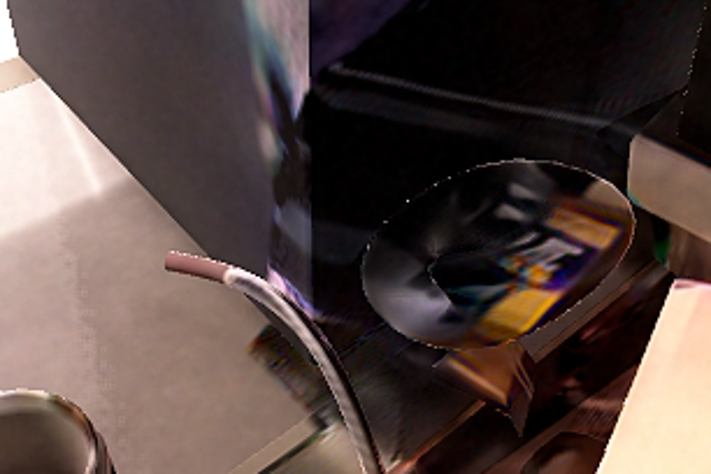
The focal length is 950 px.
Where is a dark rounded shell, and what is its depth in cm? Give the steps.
Pixel: (526, 214)
Opposite edges: (455, 174), (542, 327)
Span in the image = sqrt((542 - 455)^2 + (327 - 174)^2) = 176 px
Real span: about 9.3 cm
Distance from the camera = focal length * real span / span in the image = 950 * 9.3 / 176 = 50.2 cm
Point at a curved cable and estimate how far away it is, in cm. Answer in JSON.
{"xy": [358, 435], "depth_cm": 48.6}
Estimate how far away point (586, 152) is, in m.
0.655
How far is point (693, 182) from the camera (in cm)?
54.9
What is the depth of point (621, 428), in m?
0.490
